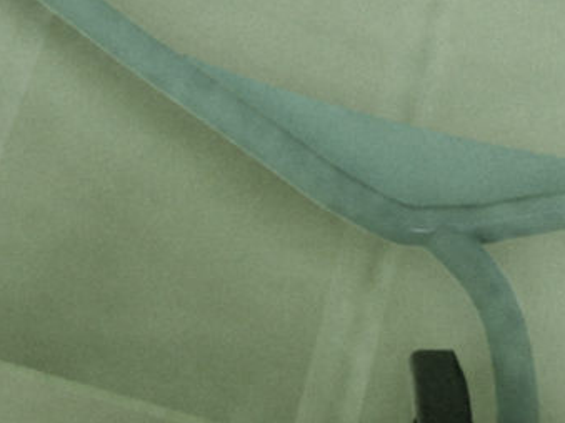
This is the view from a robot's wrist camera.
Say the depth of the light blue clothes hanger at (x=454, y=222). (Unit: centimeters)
About 17.6 cm
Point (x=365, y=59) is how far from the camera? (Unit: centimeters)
About 23.5 cm
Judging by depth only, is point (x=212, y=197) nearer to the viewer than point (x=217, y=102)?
Nope
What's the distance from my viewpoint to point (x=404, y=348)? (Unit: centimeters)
About 21.9 cm
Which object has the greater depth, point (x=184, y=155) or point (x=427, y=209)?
Point (x=184, y=155)
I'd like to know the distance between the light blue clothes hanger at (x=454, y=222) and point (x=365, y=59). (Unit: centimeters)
About 7.0 cm
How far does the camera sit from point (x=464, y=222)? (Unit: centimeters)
About 17.6 cm
